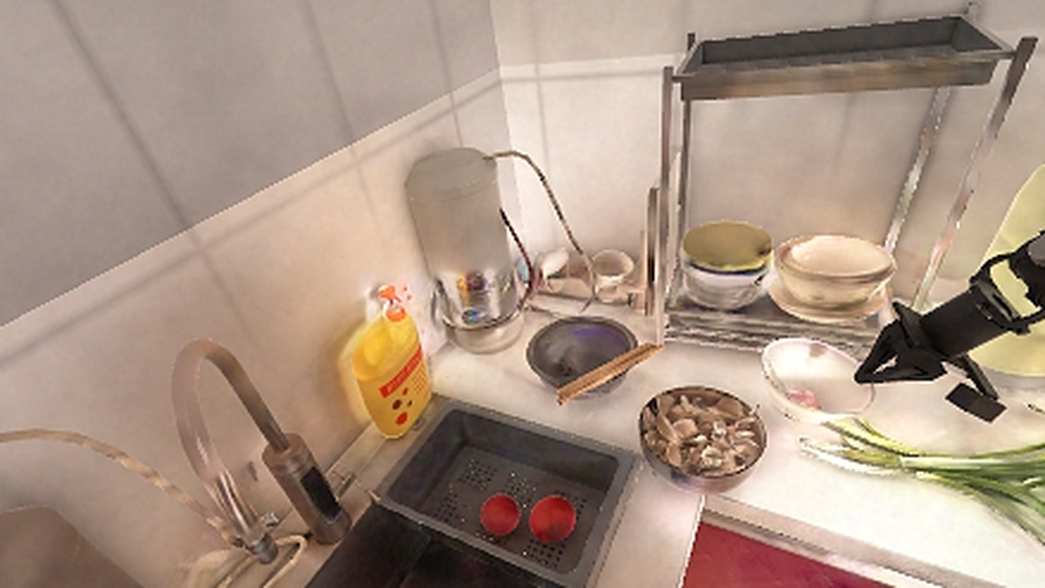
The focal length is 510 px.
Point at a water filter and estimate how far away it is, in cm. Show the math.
Pixel: (470, 305)
Opposite edges: (446, 150), (481, 349)
Apparent span = √((481 − 446)² + (349 − 150)²) = 202 px
Physical span ≈ 41.4 cm
Depth = focal length × physical span / apparent span = 510 × 41.4 / 202 = 104.5 cm
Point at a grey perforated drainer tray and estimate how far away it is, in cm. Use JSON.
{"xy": [534, 458], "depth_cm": 95.2}
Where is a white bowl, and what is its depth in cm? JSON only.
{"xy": [789, 367], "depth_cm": 71.0}
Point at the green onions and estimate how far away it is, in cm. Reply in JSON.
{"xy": [960, 465], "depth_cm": 70.4}
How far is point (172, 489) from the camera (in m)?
0.46
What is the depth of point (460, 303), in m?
1.06
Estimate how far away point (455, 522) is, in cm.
88.7
